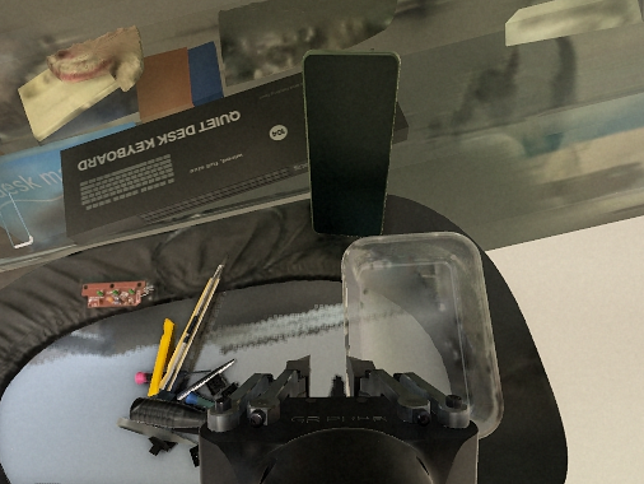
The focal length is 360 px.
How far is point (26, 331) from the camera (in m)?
0.38
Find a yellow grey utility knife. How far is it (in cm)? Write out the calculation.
Location: (181, 349)
Opposite edges: (163, 399), (210, 279)
Apparent size = sqrt((210 - 163)**2 + (399 - 279)**2) = 129 px
Real size ~ 12.2 cm
Distance = focal length * real size / apparent size = 360 * 12.2 / 129 = 34.0 cm
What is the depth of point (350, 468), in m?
0.07
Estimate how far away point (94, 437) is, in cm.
34.5
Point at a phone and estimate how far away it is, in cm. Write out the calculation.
Location: (344, 198)
Opposite edges: (351, 49), (351, 236)
Apparent size = 236 - 49 = 187 px
Real size ~ 16.0 cm
Distance = focal length * real size / apparent size = 360 * 16.0 / 187 = 30.8 cm
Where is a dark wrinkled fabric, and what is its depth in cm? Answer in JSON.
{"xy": [12, 334], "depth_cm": 37.9}
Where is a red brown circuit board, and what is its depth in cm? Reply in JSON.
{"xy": [108, 297], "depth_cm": 37.5}
